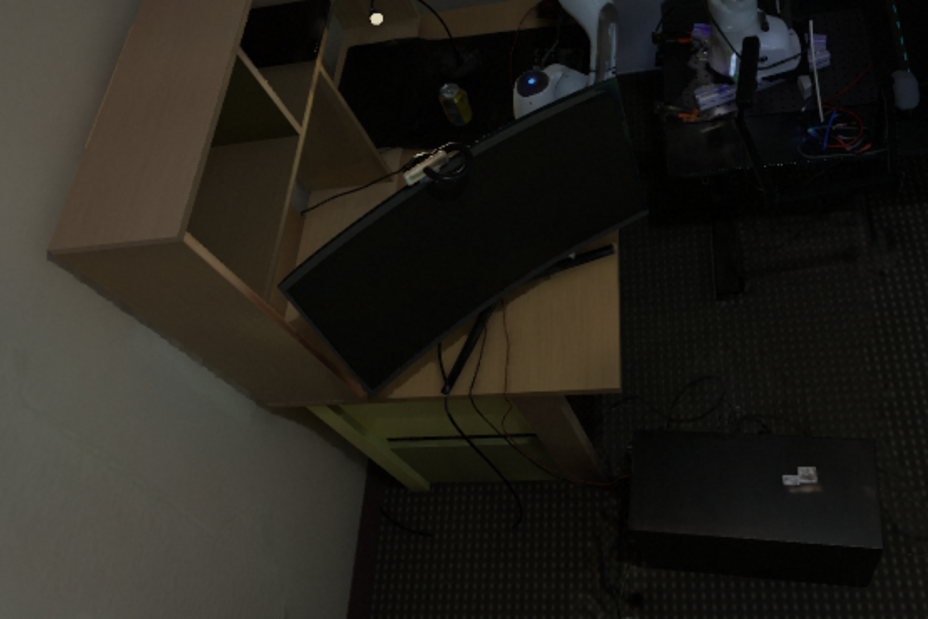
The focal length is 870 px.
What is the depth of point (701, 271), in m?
2.795
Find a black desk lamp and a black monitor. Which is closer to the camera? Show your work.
Black desk lamp: at (458, 61), depth ≈ 244.2 cm
Black monitor: at (550, 163), depth ≈ 169.8 cm
Compare the depths: 169.8 < 244.2
Closer: black monitor
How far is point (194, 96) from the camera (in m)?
1.548
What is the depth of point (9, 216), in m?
1.421
